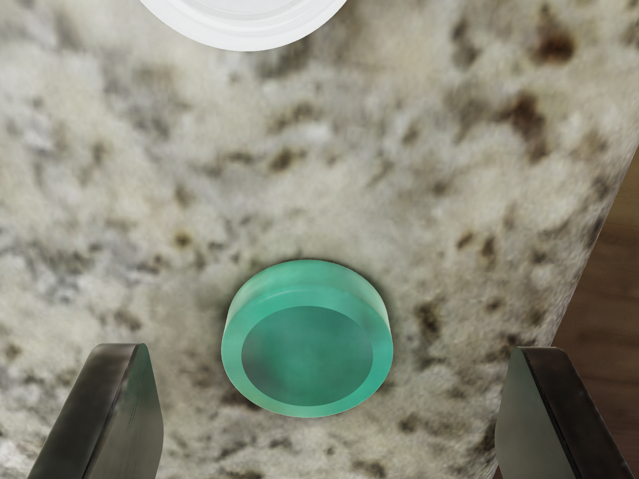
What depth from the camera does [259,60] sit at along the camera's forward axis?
8.7 centimetres

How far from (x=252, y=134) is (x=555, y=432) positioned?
0.060 m

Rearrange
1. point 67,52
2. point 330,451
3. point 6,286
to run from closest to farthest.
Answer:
point 67,52, point 6,286, point 330,451

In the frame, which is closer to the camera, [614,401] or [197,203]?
[197,203]

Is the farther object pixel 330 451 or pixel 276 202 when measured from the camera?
pixel 330 451

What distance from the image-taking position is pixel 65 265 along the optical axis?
0.346 ft

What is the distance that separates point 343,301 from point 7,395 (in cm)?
7.6

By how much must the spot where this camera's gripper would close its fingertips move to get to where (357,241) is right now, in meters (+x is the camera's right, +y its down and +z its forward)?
(0.005, -0.020, 0.014)

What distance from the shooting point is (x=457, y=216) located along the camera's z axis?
10.1 cm

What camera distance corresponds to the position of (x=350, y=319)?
100mm

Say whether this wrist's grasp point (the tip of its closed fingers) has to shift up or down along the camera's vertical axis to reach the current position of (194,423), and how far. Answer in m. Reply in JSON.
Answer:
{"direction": "down", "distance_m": 0.019}

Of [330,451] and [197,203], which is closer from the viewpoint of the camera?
[197,203]

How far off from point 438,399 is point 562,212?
4.7 cm

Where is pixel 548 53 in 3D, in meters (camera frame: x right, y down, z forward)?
(0.034, -0.028, 0.087)

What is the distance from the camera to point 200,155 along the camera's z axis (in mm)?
95

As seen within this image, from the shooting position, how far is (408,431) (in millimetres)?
128

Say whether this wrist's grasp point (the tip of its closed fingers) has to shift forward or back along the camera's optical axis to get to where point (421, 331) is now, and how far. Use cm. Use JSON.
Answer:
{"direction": "forward", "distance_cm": 2.4}

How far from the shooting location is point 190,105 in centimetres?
9.1

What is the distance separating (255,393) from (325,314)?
0.074ft

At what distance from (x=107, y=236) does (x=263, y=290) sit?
0.097 ft

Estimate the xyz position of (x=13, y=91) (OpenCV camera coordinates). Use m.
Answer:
(-0.047, -0.023, 0.089)

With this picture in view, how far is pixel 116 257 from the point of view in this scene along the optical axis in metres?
0.105

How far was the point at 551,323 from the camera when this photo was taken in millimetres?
116

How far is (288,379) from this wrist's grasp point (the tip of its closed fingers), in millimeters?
19

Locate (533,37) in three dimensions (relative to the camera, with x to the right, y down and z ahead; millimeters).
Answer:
(32, -30, 86)

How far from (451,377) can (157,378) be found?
0.198 feet

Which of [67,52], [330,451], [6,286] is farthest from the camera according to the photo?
[330,451]
